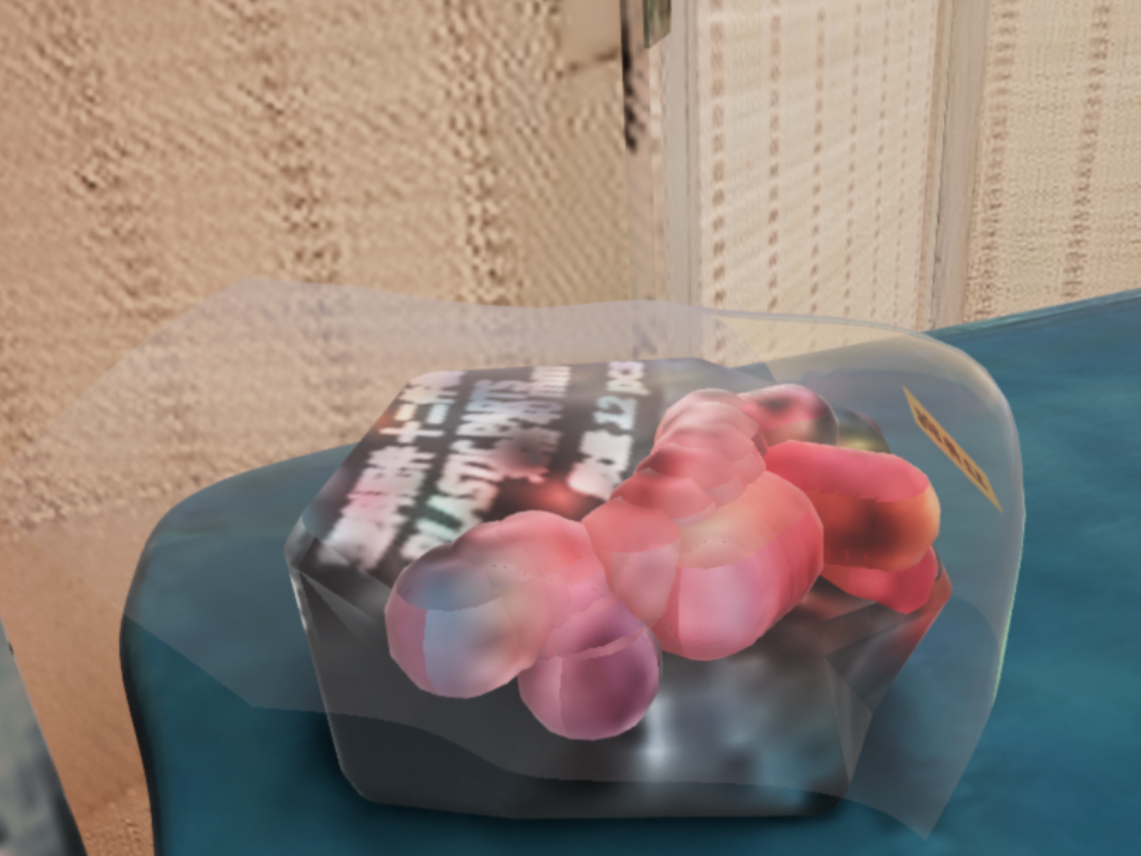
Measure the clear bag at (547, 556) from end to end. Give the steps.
Physical size ≈ 14.0 cm
Edge pixels: (11, 526), (1015, 584)
Apparent size = √((1015 - 11)² + (584 - 526)²) = 1006 px
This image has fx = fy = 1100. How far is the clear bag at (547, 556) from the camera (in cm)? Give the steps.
Depth = focal length · physical size / apparent size = 1100 · 14.0 / 1006 = 15.3 cm
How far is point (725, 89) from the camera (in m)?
0.44
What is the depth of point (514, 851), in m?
0.17
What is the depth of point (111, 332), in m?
0.47
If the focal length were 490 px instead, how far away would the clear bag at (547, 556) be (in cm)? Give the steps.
Depth = focal length · physical size / apparent size = 490 · 14.0 / 1006 = 6.8 cm
